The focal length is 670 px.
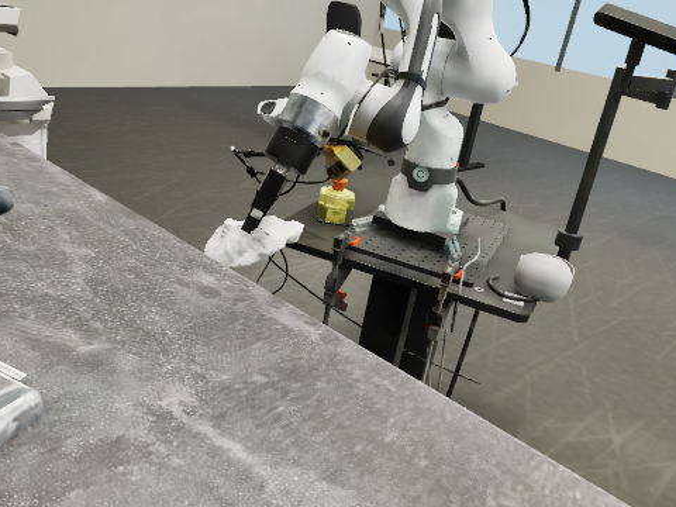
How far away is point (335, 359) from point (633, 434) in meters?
1.96

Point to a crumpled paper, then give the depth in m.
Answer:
[265, 244], 1.001 m

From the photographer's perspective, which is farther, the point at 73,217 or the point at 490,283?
the point at 490,283

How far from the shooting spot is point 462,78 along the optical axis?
1327 mm

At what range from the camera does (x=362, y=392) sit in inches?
28.50

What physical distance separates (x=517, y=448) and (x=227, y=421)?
0.29 m

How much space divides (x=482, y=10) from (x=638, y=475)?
160.3 cm

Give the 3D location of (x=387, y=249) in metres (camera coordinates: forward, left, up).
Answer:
(1.429, -0.106, 0.007)

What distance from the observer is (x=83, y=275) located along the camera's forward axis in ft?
2.79

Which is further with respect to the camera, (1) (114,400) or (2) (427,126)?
(2) (427,126)

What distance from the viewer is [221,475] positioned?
56.9 cm

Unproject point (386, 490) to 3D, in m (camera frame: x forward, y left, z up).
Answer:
(0.590, -0.042, -0.208)

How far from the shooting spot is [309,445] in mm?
626

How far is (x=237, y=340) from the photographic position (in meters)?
0.77

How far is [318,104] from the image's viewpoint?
1.01m

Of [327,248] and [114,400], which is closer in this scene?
[114,400]

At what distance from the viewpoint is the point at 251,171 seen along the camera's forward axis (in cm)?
121.6

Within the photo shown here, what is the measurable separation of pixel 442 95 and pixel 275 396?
2.904 ft
